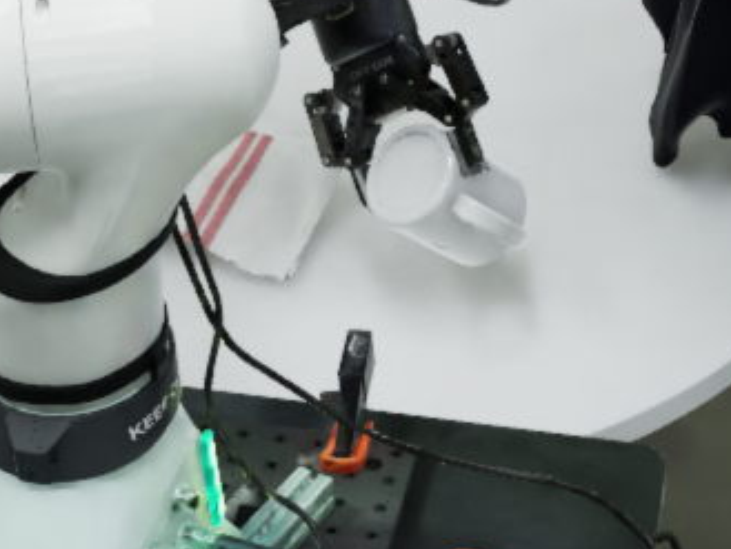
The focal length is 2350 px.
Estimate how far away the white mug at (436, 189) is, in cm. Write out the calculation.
Physical size ≈ 13.2 cm
Opposite edges: (373, 156), (526, 237)
Apparent size = √((526 - 373)² + (237 - 156)²) = 173 px
Depth = focal length · physical size / apparent size = 2350 · 13.2 / 173 = 179.3 cm
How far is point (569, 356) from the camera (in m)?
1.760
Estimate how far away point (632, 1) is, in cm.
215.6
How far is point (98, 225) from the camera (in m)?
1.216
